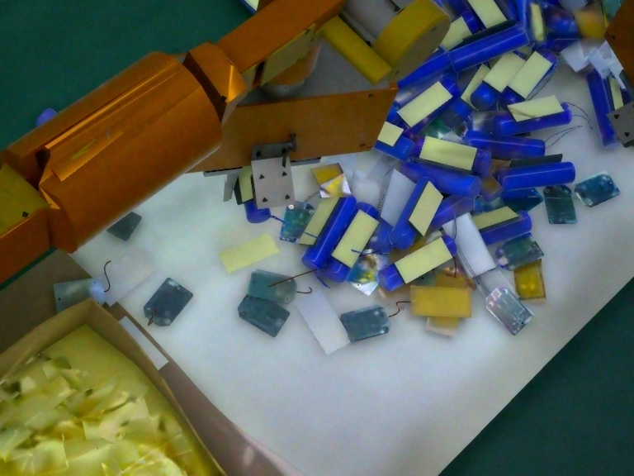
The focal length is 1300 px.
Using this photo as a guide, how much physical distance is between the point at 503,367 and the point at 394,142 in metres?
0.20

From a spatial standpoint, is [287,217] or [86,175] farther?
[287,217]

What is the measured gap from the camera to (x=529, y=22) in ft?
3.62

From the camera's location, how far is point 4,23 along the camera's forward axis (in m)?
1.07

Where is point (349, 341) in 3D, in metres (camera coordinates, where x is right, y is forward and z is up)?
(0.025, 0.993, -0.079)

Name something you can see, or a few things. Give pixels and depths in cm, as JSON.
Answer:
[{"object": "dark blue-grey slab", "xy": [160, 302], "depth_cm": 98.1}, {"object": "blue battery", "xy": [264, 215], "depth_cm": 96.1}]

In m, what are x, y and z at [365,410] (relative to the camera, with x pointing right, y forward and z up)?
(0.036, 0.974, -0.129)

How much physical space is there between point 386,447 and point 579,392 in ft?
3.21

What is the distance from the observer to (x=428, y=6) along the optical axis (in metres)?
0.69

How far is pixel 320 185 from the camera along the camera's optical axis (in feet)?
3.37

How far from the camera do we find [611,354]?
1918 mm

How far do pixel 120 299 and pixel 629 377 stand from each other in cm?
111.8

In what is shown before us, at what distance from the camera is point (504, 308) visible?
102.4 cm

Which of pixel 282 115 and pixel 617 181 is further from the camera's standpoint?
pixel 617 181

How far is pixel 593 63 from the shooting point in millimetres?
1106

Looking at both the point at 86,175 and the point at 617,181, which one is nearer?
the point at 86,175

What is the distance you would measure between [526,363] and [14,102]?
1.497 ft

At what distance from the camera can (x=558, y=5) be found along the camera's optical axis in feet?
3.85
